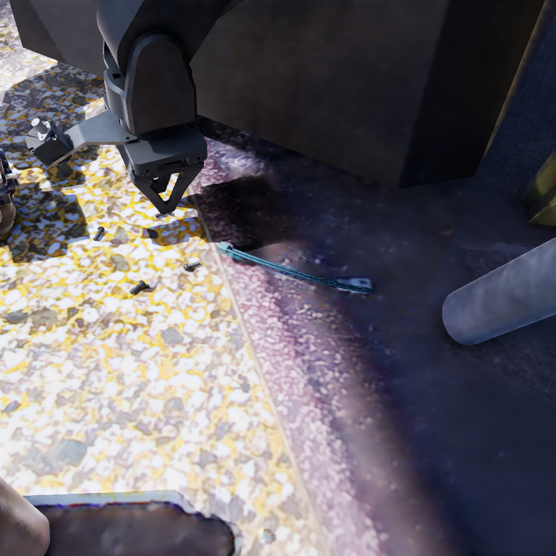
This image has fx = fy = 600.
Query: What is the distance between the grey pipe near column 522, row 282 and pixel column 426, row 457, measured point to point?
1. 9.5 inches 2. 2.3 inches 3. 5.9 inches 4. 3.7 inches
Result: 3
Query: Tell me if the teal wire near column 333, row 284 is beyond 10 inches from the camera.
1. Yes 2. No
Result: 1
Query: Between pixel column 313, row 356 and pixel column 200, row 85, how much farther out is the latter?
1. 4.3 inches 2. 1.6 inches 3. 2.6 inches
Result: 1
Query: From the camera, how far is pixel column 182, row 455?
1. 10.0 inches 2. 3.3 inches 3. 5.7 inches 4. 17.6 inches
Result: 4
